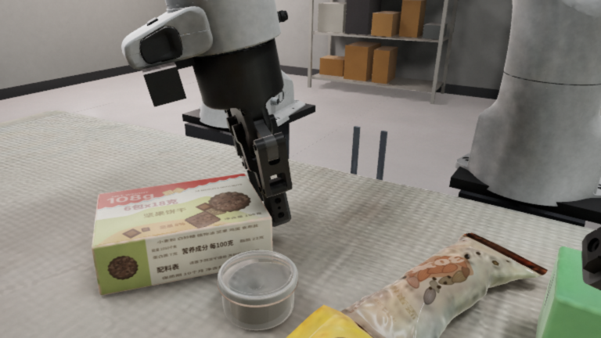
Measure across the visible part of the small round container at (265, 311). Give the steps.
Real size ≈ 5.2 cm
Edge pixels: (224, 313), (292, 310)
Apparent size = √((292 − 224)² + (313 − 310)²) = 68 px
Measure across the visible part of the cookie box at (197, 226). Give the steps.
Real size ≈ 14.7 cm
Edge pixels: (91, 246), (269, 214)
Apparent size = √((269 − 91)² + (246 − 214)²) = 181 px
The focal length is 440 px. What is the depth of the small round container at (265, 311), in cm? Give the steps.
Depth = focal length × real size ÷ apparent size = 440 × 5.2 ÷ 68 = 33.6 cm
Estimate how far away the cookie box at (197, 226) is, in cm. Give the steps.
Depth = focal length × real size ÷ apparent size = 440 × 14.7 ÷ 181 = 35.7 cm
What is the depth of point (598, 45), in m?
0.455
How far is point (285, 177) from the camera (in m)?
0.378
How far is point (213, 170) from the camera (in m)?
0.606
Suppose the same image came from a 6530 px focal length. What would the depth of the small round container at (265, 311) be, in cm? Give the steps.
Depth = focal length × real size ÷ apparent size = 6530 × 5.2 ÷ 68 = 499.4 cm
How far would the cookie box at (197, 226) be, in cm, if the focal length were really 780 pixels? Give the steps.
Depth = focal length × real size ÷ apparent size = 780 × 14.7 ÷ 181 = 63.3 cm
